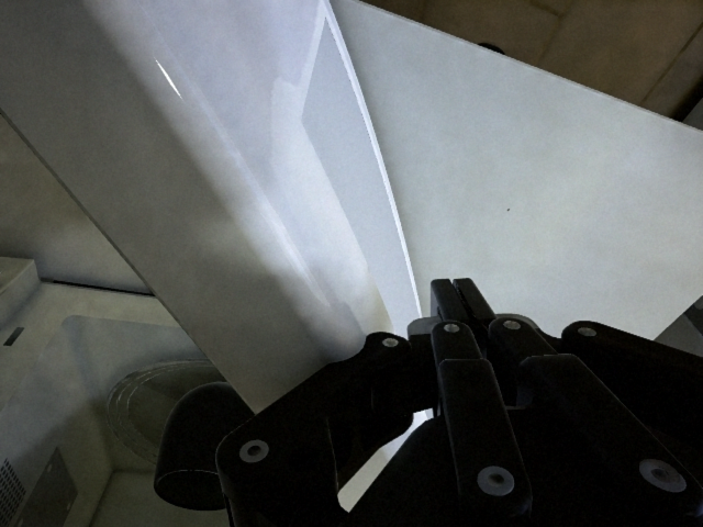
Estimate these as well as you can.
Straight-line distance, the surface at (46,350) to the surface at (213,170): 45 cm.
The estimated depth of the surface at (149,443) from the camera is 59 cm.
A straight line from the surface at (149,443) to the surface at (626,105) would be 67 cm long.
